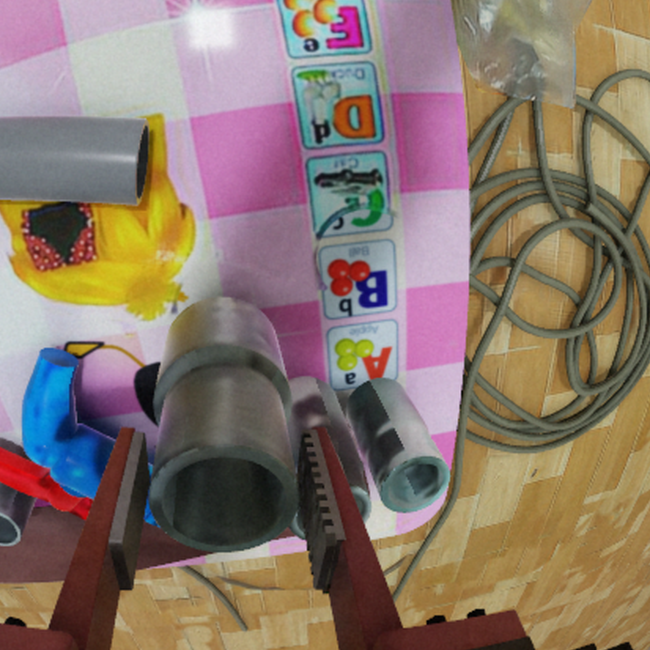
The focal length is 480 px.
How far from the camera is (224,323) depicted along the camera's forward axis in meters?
0.155

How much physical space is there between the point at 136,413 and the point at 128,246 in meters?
0.083

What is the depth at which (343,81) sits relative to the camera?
17.9cm

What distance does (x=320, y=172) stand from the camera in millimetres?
192

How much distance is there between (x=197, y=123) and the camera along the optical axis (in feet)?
0.571

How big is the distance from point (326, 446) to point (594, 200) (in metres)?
0.604

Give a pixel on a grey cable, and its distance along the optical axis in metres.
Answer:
(584, 391), 0.674 metres

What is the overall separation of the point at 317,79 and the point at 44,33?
10.9cm

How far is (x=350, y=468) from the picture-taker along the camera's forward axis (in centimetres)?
17.3

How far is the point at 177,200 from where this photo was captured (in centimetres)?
18.4

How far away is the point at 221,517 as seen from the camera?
0.125 m

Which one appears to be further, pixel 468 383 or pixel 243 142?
pixel 468 383

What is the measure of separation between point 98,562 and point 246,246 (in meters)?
0.144

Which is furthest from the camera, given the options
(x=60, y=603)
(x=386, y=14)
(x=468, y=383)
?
(x=468, y=383)

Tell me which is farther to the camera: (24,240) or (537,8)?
(537,8)

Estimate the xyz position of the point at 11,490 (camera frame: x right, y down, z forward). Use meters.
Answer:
(-0.160, 0.084, 0.200)

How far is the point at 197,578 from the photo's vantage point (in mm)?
715

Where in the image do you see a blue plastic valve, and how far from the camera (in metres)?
(57, 469), 0.185 metres

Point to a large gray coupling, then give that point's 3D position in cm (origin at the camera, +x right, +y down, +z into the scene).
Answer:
(246, 402), at (-2.0, 2.0, 12.1)

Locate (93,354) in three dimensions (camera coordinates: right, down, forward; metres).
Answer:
(-0.105, 0.012, 0.201)

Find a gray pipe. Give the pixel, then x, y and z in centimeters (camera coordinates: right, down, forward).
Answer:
(5, 145), at (-10.3, -6.5, 13.0)
